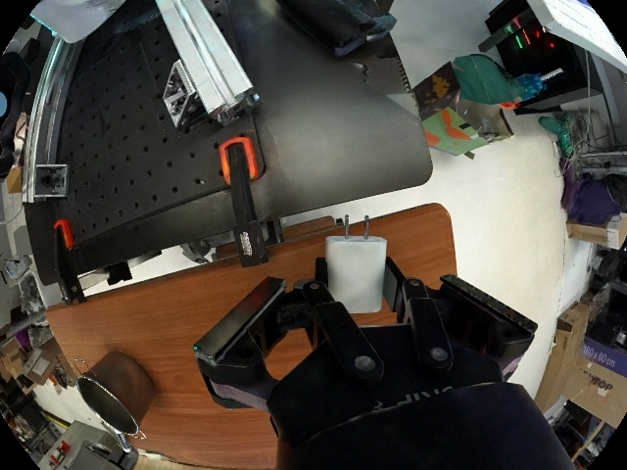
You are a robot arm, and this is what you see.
Could you estimate how far the metal container at (131,384) is from the camera? Answer: 0.196m.
Which is closer to the camera if you compare the white charger at (361,285) and the spot at pixel (304,195)? Answer: The white charger at (361,285).
depth of the spot at pixel (256,404) Answer: 0.069m.
camera to the spot at pixel (304,50) distance pls Answer: 0.197m.
